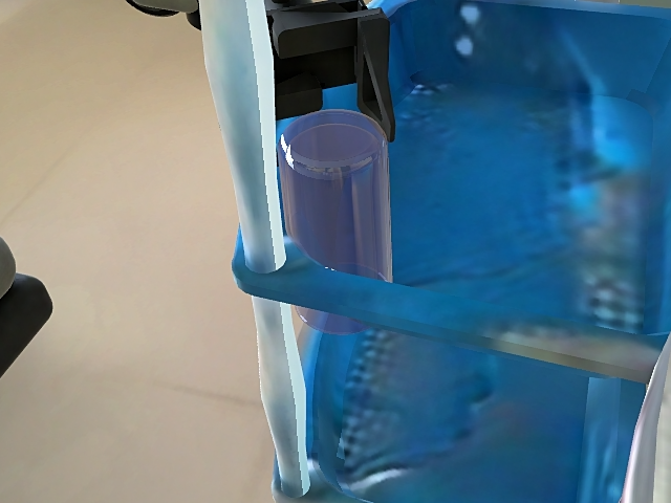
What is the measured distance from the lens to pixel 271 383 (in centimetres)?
48.8

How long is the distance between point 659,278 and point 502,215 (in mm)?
123

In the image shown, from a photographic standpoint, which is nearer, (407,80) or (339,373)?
(407,80)

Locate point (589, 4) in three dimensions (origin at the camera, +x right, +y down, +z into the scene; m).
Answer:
(0.231, -0.225, 0.648)

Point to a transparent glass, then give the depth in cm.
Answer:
[320, 205], 39.9 cm

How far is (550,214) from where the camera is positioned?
0.548 m

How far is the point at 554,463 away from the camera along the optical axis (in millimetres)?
658

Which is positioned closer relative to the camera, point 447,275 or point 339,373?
point 447,275

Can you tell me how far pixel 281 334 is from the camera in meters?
0.459

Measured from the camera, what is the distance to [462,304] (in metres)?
0.393

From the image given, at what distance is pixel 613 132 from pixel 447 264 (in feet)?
0.738

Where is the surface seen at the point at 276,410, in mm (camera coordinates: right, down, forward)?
(-42, 112, 505)

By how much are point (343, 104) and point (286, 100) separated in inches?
5.18

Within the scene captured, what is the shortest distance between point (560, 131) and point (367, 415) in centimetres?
32.5

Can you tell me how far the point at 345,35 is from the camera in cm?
45.4

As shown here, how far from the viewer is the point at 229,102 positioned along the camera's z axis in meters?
0.340

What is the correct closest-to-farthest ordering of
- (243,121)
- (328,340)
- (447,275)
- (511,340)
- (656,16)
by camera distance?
(243,121) < (511,340) < (447,275) < (656,16) < (328,340)

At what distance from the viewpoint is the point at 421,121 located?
25.60 inches
